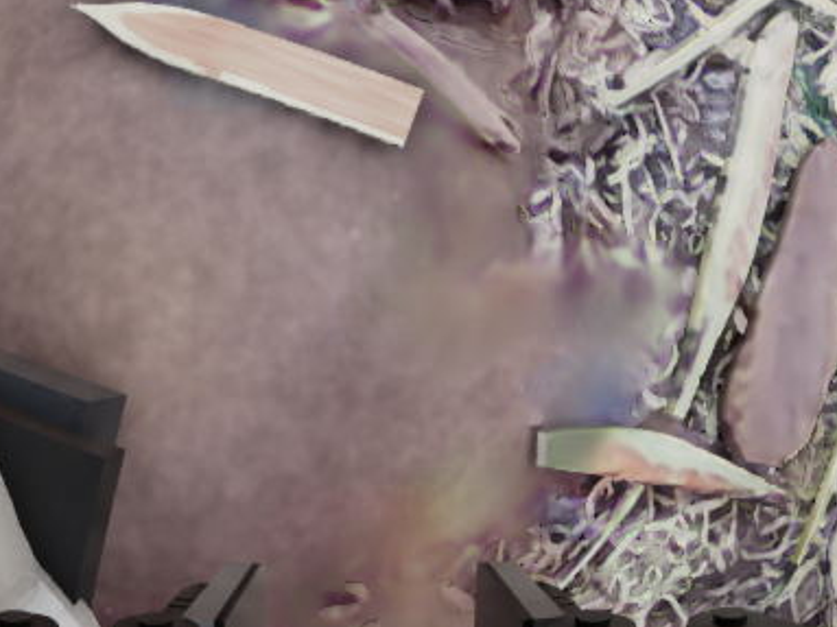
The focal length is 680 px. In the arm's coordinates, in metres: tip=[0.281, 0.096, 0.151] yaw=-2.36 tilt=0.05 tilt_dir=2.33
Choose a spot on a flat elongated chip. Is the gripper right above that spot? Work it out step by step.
Flat elongated chip: pixel (774, 344)
Where the gripper would land: (367, 480)
Gap right in the picture ≈ 0.212 m
Gap up in the picture ≈ 0.049 m
Picture right, in the arm's axes = (cos(yaw), sin(yaw)) = (cos(-2.36), sin(-2.36)) = (-0.710, -0.704)
Picture up, in the arm's axes = (-sin(yaw), cos(yaw)) = (0.704, -0.710)
Move = gap right × picture right + gap up × picture up = 0.212 × (-0.710, -0.704) + 0.049 × (0.704, -0.710) = (-0.116, -0.184) m
Goal = tip + move = (0.281, 0.096) + (-0.116, -0.184) = (0.165, -0.088) m
Length of the move = √((-0.116)² + (-0.184)²) = 0.218 m
Lined up (within 0.02 m)? 0.218 ≥ 0.02, so no
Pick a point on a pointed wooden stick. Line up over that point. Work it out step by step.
Pointed wooden stick: pixel (206, 51)
Where the gripper would land: (367, 480)
Gap right in the picture ≈ -0.061 m
Gap up in the picture ≈ 0.165 m
Picture right, in the arm's axes = (cos(yaw), sin(yaw)) = (cos(-2.36), sin(-2.36)) = (-0.710, -0.704)
Picture up, in the arm's axes = (-sin(yaw), cos(yaw)) = (0.704, -0.710)
Move = gap right × picture right + gap up × picture up = -0.061 × (-0.710, -0.704) + 0.165 × (0.704, -0.710) = (0.159, -0.074) m
Goal = tip + move = (0.281, 0.096) + (0.159, -0.074) = (0.440, 0.022) m
Length of the move = √(0.159² + (-0.074)²) = 0.175 m
Lined up before the move (within 0.02 m)? 0.175 ≥ 0.02, so no
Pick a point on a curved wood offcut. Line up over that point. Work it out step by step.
Curved wood offcut: pixel (647, 446)
Where the gripper would land: (367, 480)
Gap right in the picture ≈ 0.130 m
Gap up in the picture ≈ 0.003 m
Picture right, in the arm's axes = (cos(yaw), sin(yaw)) = (cos(-2.36), sin(-2.36)) = (-0.710, -0.704)
Picture up, in the arm's axes = (-sin(yaw), cos(yaw)) = (0.704, -0.710)
Move = gap right × picture right + gap up × picture up = 0.130 × (-0.710, -0.704) + 0.003 × (0.704, -0.710) = (-0.090, -0.094) m
Goal = tip + move = (0.281, 0.096) + (-0.090, -0.094) = (0.191, 0.002) m
Length of the move = √((-0.090)² + (-0.094)²) = 0.130 m
Lined up before the move (within 0.02 m)? 0.130 ≥ 0.02, so no
